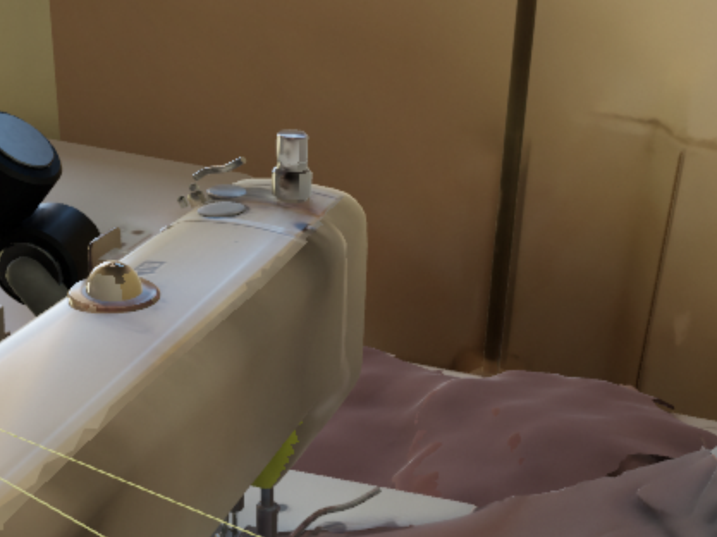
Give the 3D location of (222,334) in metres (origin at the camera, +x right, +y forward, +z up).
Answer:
(-0.055, 0.500, -0.028)

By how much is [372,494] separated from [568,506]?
0.425 feet

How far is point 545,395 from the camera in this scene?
1056 mm

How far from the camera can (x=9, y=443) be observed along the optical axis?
1.325 feet

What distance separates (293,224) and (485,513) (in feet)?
0.88

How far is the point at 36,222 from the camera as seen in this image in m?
0.81

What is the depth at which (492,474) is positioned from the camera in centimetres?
92.6

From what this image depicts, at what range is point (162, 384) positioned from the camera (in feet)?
1.49

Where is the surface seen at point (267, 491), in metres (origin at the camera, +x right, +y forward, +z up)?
(-0.054, 0.721, -0.135)

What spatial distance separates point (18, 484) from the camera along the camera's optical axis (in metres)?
0.38

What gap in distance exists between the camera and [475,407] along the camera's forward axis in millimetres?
1023

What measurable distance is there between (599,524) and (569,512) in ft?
0.11

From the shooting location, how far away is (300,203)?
64.2 centimetres

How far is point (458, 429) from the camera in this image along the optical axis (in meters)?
1.00

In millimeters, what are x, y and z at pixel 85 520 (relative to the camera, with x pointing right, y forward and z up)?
(-87, 393, -82)
